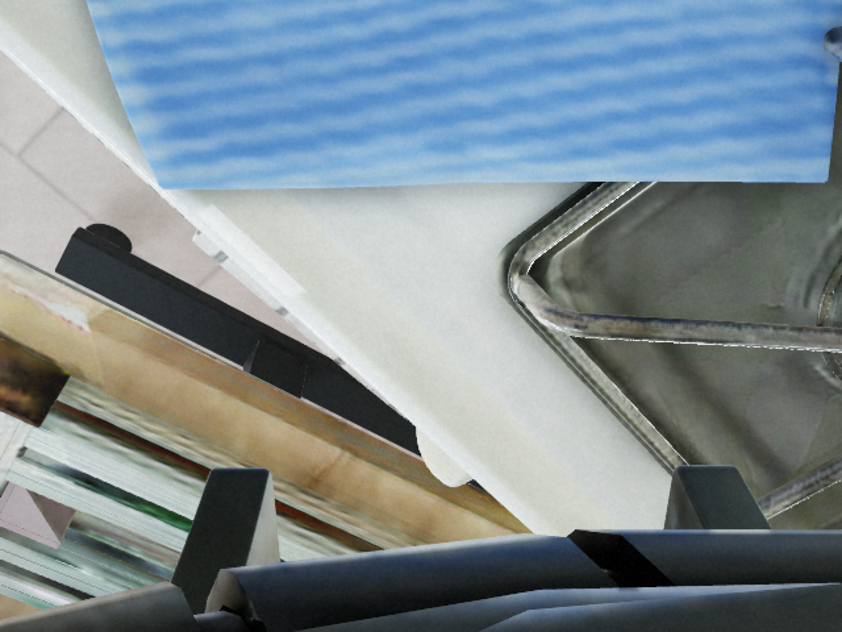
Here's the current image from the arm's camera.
Prompt: how far forward must the claw go to be level with the burner grate near (805, 337)
Measure in mm.
Response: 115 mm

Prompt: Which direction, left or right, aligns the end effector with the burner grate near (805, 337)?
Response: right

Prompt: What lateral correction lines the TCP up with the spot at pixel (180, 450)? Measure in mm.
Response: 124 mm to the left

Prompt: where's the spot at pixel (622, 52) from the tool tip, lateral vertical and depth
Measure in mm.
Response: 45 mm to the right, 31 mm up, 141 mm forward

